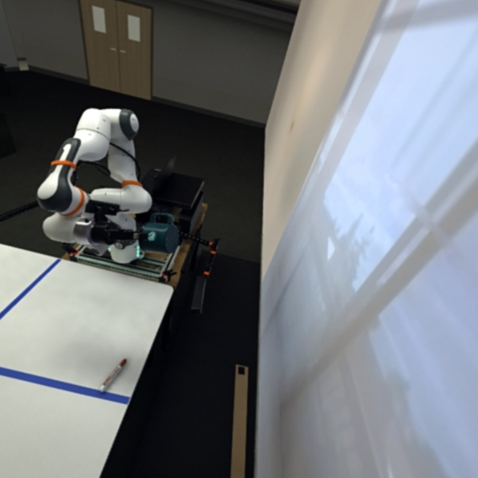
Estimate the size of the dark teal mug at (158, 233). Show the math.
Real size ≈ 12.8 cm
Endpoints: (157, 253), (160, 213)
Size in pixels = √((160 - 157)² + (253 - 213)²) = 40 px
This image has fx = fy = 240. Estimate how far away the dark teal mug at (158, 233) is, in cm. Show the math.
Distance from the camera = focal length × real size / size in pixels = 240 × 12.8 / 40 = 76.8 cm
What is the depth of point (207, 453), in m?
1.323
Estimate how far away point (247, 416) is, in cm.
149.2
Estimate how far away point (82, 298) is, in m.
1.103
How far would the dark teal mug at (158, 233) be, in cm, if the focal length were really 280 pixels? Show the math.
Distance from the camera = focal length × real size / size in pixels = 280 × 12.8 / 40 = 89.6 cm
